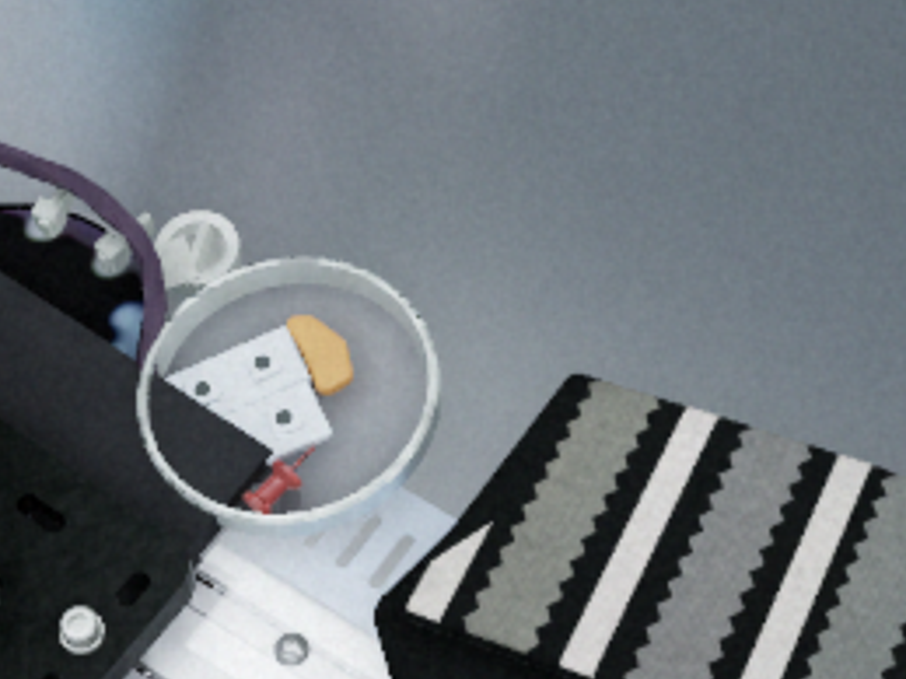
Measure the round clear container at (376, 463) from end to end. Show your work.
True span ~ 8.2 cm
Edge pixels: (187, 500), (396, 291)
Span in pixels = sqrt((396 - 187)**2 + (500 - 291)**2) = 296 px
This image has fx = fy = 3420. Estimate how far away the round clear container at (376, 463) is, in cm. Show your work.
Distance = focal length * true span / span in pixels = 3420 * 8.2 / 296 = 94.7 cm
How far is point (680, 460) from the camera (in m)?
0.886
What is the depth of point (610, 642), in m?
0.861
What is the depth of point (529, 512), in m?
0.886
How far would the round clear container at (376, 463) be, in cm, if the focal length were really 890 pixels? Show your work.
Distance = focal length * true span / span in pixels = 890 * 8.2 / 296 = 24.7 cm
